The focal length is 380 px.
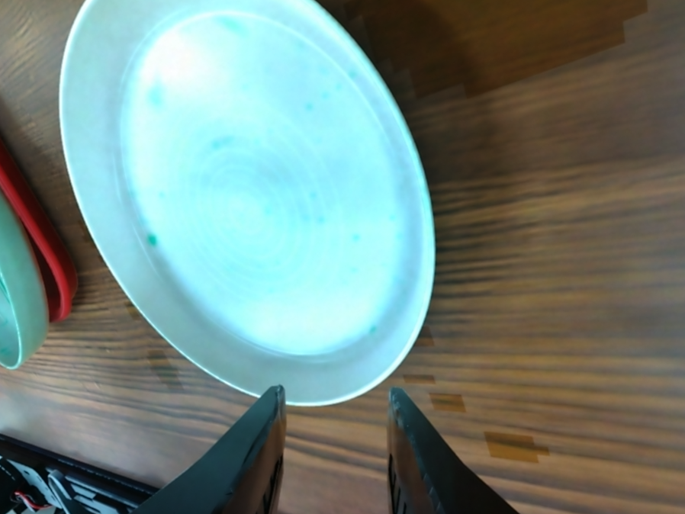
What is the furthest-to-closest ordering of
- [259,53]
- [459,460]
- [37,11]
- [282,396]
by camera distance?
[37,11], [259,53], [282,396], [459,460]

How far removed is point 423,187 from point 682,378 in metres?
0.105

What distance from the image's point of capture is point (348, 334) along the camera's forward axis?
6.87 inches

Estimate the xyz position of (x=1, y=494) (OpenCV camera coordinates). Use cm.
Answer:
(-44.6, 31.0, 50.9)

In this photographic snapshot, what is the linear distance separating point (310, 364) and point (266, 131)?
113mm

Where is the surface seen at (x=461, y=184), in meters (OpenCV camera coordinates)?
(0.040, -0.025, 0.127)

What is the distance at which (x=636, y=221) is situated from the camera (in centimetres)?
10.8

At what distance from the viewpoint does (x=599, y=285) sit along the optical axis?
4.69 inches

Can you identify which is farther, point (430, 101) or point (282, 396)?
point (430, 101)

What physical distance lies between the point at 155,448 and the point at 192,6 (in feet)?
1.182

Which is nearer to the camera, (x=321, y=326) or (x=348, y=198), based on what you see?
(x=348, y=198)

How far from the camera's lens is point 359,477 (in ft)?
0.732

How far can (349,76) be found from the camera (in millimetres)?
125

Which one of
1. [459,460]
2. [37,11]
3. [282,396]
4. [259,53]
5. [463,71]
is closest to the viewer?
[459,460]

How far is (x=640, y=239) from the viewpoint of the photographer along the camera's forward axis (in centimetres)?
10.9

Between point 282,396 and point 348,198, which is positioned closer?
point 282,396

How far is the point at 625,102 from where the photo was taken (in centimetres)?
9.8

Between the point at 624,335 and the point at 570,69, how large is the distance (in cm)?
8.5

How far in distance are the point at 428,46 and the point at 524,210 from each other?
0.194ft

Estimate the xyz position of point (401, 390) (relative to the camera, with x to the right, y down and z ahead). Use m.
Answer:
(0.014, 0.032, 0.090)

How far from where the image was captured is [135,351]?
0.290 meters

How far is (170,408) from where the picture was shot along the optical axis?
0.302 meters

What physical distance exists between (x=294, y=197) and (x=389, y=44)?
6.6cm
